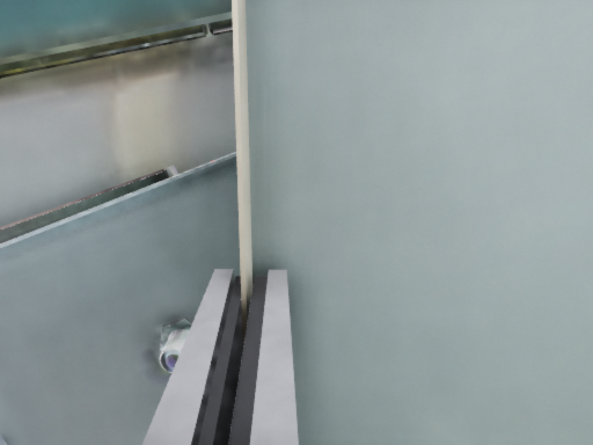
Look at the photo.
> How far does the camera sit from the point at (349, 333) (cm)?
10.0 centimeters
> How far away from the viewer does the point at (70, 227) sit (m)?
0.158 meters
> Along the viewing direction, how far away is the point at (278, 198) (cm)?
9.3 centimeters
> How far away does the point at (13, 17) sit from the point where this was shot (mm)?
173 millimeters
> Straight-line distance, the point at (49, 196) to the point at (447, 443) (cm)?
18.2 centimeters
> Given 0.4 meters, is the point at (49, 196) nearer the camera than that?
yes
